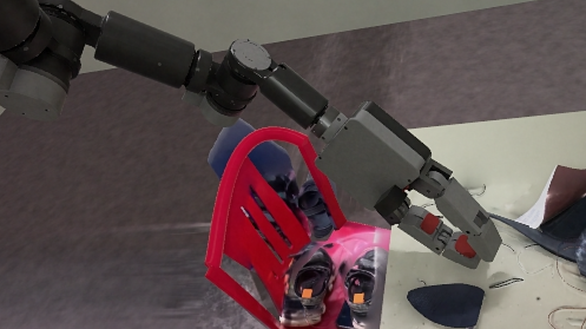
Operator: Depth difference? the spot at pixel (x=209, y=277) vs. the spot at pixel (x=396, y=222).
Robot: By about 0.161 metres.
Operator: The curled brown sandpaper seen at (x=560, y=182) from the spot at pixel (x=11, y=107), distance?
Robot: roughly 0.756 metres
Operator: The curled brown sandpaper seen at (x=560, y=182) is less than 0.58 metres from camera, true? Write 1 for yes and 0 for no.
Robot: 0
Operator: How far from the spot at pixel (x=396, y=222) is the spot at pixel (x=329, y=250)?
Robot: ~0.370 metres
Operator: Depth of the spot at pixel (x=329, y=250) from the viewer?
Robot: That's 1.156 metres.
